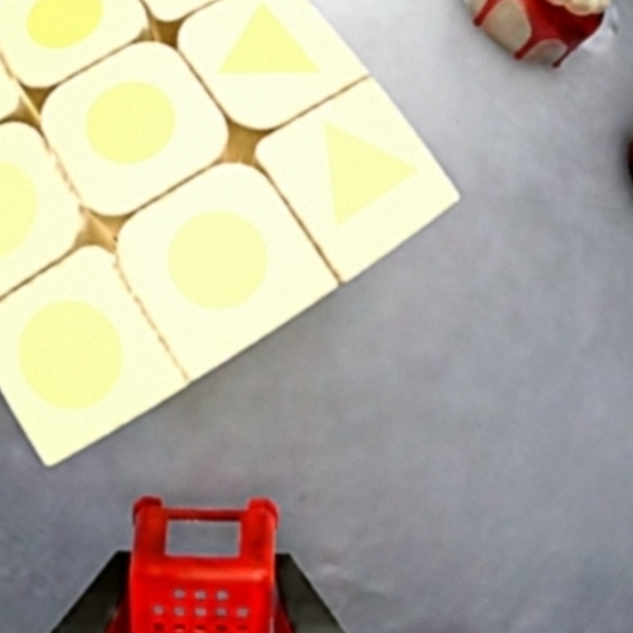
[request] How far away from the viewer does the red toy stool at column 195, row 576 sit (centimeters)?
[reply] 9.0 centimeters
[request] Would you say point column 564, row 448 or point column 128, row 225 is farther from the camera?
[reply] point column 564, row 448
[request] Need to know if point column 375, row 199 is further from the camera than point column 480, row 438. (Y/N)
[reply] N
[request] distance from camera to the puzzle cube at column 146, row 203 (centimeters)?
[reply] 7.8 centimeters
[request] I need the actual distance from point column 375, row 199 to point column 480, row 438, not the on-screen one. I need it in centimeters.
[reply] 13.0 centimeters
